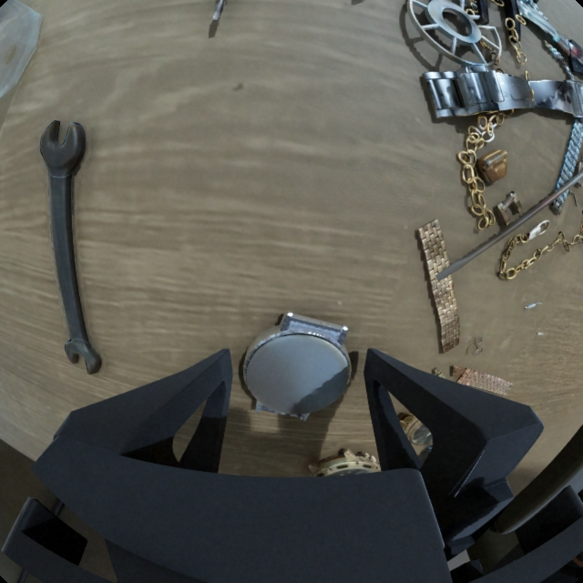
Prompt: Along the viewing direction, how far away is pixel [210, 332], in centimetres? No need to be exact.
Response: approximately 12 cm

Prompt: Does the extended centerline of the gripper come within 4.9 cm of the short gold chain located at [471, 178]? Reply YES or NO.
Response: NO

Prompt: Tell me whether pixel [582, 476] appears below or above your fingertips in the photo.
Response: below

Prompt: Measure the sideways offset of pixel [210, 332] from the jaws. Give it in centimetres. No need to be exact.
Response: 4 cm to the left

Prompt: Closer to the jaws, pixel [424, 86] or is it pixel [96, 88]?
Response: pixel [424, 86]

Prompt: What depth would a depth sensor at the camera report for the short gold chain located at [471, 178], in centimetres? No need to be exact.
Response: approximately 9 cm

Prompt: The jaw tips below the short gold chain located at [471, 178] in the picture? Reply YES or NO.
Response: YES

